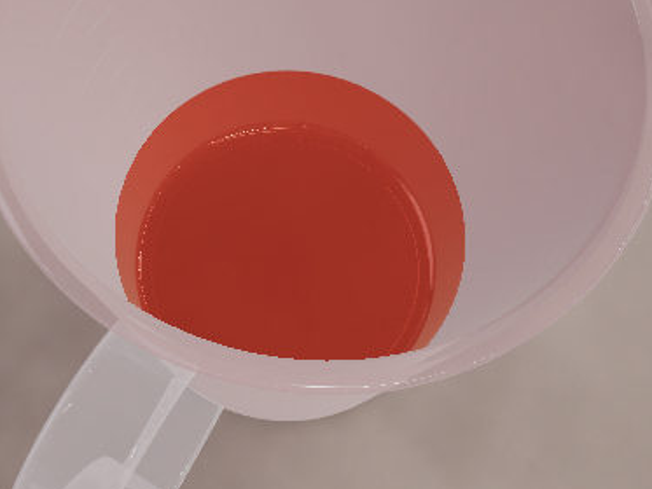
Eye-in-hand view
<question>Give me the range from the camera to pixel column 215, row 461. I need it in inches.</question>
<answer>6.7 in from the camera.</answer>
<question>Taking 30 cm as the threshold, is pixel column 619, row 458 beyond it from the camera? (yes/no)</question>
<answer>no</answer>
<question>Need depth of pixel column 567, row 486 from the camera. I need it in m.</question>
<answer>That's 0.175 m.</answer>
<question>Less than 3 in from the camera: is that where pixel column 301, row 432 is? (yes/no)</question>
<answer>no</answer>
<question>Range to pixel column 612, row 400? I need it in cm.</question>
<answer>Somewhere near 18.1 cm.</answer>
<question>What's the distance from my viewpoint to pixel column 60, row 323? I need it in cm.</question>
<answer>Roughly 17.5 cm from the viewpoint.</answer>
